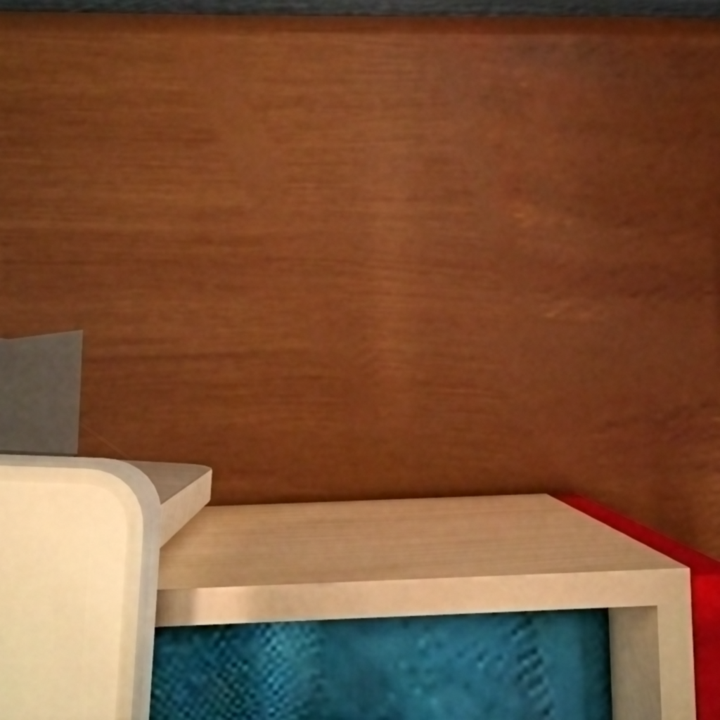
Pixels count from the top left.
Between the spot at pixel (395, 233) and the spot at pixel (560, 608), what's closest to the camera? Format: JSON
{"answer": "spot at pixel (560, 608)"}
I want the one farther from the camera, the spot at pixel (145, 581) or the spot at pixel (644, 152). Format: JSON
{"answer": "spot at pixel (644, 152)"}
What's the distance from my viewpoint to the spot at pixel (685, 166)? I need it in cm. Format: JSON
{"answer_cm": 21.4}
depth from camera for the spot at pixel (431, 80)
I need it in cm. Format: JSON
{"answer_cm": 21.3}
Let me know the depth of the spot at pixel (705, 121). I need it in cm. Format: JSON
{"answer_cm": 21.5}
Quick check: how far is the spot at pixel (145, 581) from the spot at pixel (685, 166)? I need it in cm. Format: JSON
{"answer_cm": 18.5}
